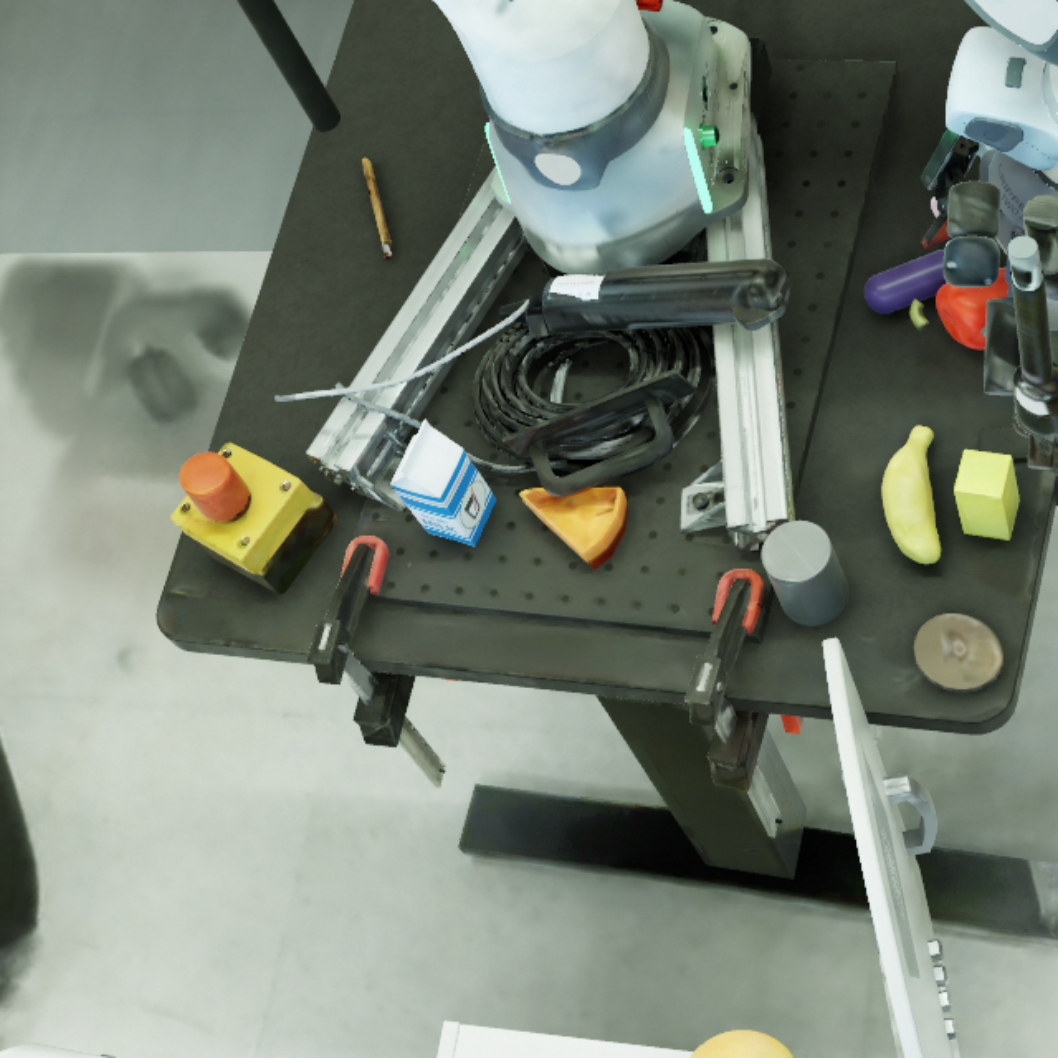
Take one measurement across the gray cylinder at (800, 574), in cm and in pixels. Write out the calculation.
True size ≈ 4.3 cm
Edges: (773, 586), (837, 559)
Apparent size = sqrt((837 - 773)^2 + (586 - 559)^2) = 69 px
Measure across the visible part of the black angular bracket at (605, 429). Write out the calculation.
True size ≈ 5.4 cm
Edges: (594, 401), (623, 474)
Apparent size = sqrt((623 - 594)^2 + (474 - 401)^2) = 79 px
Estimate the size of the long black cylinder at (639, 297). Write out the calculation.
True size ≈ 18.4 cm
Edges: (529, 301), (789, 293)
Apparent size = sqrt((789 - 529)^2 + (301 - 293)^2) = 260 px
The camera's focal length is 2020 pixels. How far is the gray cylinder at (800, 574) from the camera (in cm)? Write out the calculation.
Depth = focal length * true size / apparent size = 2020 * 4.3 / 69 = 125.9 cm
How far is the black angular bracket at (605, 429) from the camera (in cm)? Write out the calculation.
Depth = focal length * true size / apparent size = 2020 * 5.4 / 79 = 138.1 cm
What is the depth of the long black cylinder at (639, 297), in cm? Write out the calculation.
Depth = focal length * true size / apparent size = 2020 * 18.4 / 260 = 143.0 cm
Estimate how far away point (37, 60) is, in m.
2.782
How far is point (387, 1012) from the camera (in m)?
2.014
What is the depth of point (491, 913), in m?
2.030
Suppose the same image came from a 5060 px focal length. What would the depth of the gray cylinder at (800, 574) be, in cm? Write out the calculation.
Depth = focal length * true size / apparent size = 5060 * 4.3 / 69 = 315.3 cm
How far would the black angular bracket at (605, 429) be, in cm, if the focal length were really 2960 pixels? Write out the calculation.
Depth = focal length * true size / apparent size = 2960 * 5.4 / 79 = 202.3 cm
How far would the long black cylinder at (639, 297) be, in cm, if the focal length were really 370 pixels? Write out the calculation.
Depth = focal length * true size / apparent size = 370 * 18.4 / 260 = 26.2 cm
